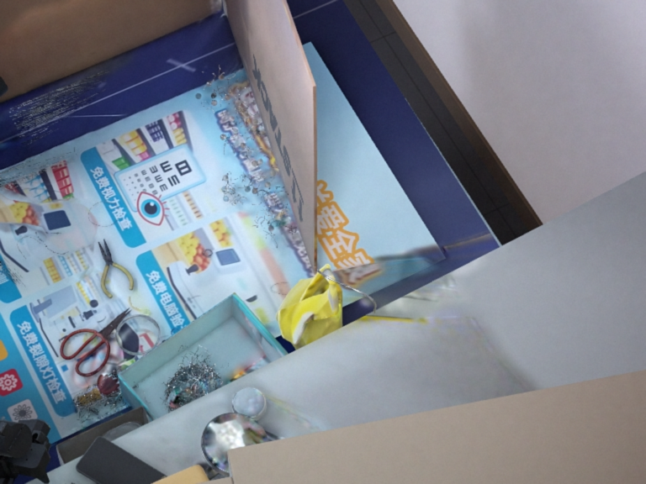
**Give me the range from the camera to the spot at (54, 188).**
360 centimetres

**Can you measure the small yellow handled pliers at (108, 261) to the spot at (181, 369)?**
32 centimetres

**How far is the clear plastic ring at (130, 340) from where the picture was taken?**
343 centimetres

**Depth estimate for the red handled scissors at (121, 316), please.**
345 centimetres

